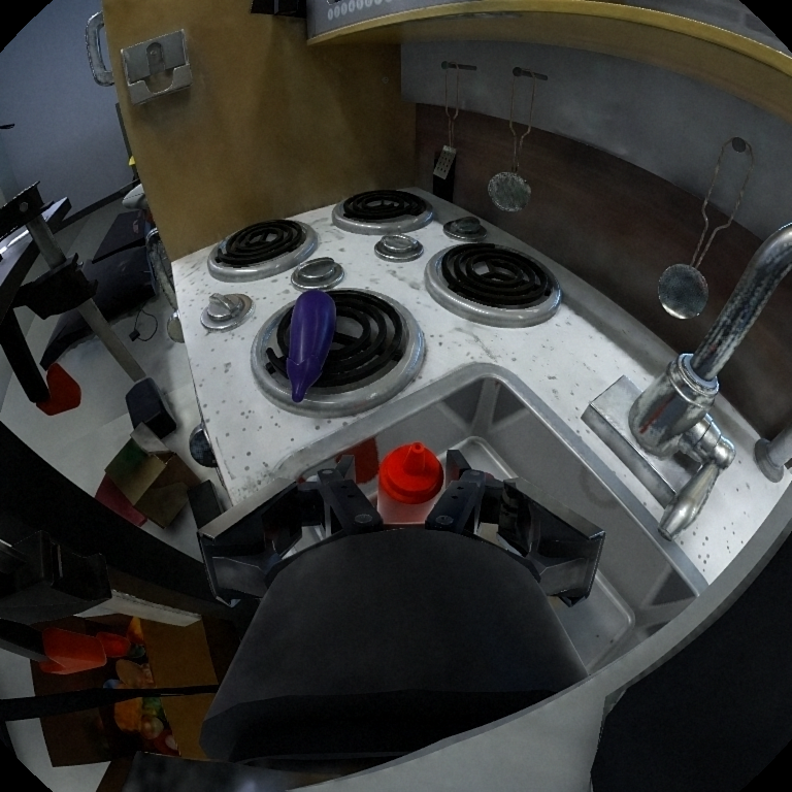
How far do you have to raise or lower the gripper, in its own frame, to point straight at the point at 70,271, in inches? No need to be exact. up by 6 inches
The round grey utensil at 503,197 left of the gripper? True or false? false
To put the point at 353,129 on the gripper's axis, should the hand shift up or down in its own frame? up
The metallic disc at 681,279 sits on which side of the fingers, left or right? right
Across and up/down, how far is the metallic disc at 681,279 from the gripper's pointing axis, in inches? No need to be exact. right by 8 inches / up by 5 inches
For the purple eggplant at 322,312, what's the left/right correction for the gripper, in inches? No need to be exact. left by 2 inches
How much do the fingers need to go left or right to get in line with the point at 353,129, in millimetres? left by 60 millimetres
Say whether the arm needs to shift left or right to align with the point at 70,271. left
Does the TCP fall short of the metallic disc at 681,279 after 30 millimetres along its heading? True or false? false
